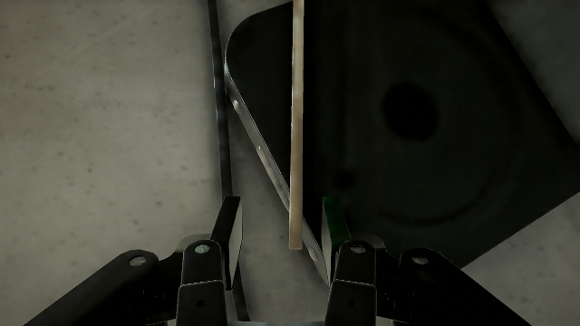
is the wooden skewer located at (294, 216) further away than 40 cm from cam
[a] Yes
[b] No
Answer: [b] No
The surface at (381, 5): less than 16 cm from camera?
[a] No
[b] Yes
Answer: [a] No
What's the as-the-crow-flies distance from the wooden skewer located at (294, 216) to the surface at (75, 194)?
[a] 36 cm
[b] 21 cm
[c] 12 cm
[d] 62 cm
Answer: [c] 12 cm
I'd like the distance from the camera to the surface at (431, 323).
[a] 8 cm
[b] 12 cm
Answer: [b] 12 cm
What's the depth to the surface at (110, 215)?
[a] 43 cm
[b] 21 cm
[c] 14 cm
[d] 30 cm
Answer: [b] 21 cm
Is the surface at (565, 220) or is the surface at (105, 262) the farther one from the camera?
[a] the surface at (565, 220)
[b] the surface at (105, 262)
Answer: [a] the surface at (565, 220)
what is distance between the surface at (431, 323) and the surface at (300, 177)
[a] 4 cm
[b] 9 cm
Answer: [b] 9 cm
